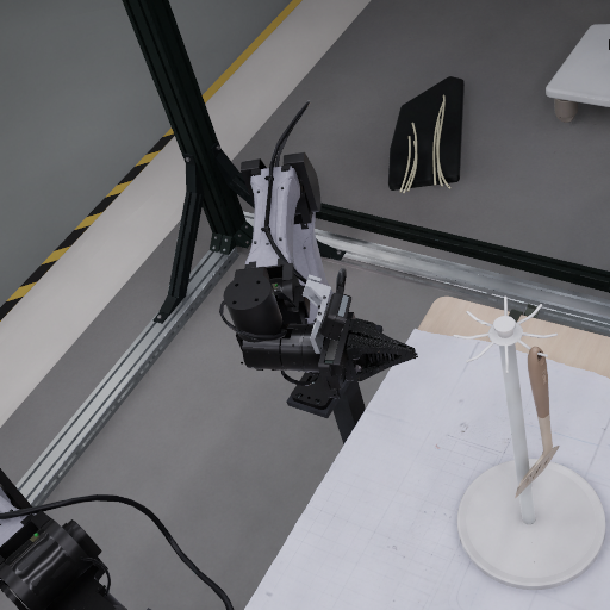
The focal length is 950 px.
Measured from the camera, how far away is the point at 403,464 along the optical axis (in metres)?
1.497

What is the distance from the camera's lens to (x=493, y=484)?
1.425 metres

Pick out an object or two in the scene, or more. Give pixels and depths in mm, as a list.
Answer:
- slotted spatula (535, 369): 1073 mm
- white utensil stand (537, 533): 1353 mm

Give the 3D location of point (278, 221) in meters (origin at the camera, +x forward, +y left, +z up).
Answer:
(1.262, 0.036, 0.111)

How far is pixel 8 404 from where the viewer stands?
107.10 inches

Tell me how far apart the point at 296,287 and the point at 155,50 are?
4.782 feet

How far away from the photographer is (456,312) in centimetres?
172.0

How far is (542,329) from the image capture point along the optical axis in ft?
5.413

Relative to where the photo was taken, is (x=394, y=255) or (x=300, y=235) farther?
(x=394, y=255)

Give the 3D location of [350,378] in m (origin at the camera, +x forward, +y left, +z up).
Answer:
(1.135, -0.055, -0.087)

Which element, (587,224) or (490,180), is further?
(490,180)

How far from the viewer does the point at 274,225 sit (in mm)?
1256

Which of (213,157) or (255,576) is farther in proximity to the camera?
(213,157)

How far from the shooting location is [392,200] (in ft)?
9.734

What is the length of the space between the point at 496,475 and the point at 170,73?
1506 millimetres

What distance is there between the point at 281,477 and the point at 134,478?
15.49 inches

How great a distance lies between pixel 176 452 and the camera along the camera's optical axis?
2.460 meters

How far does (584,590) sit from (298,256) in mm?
623
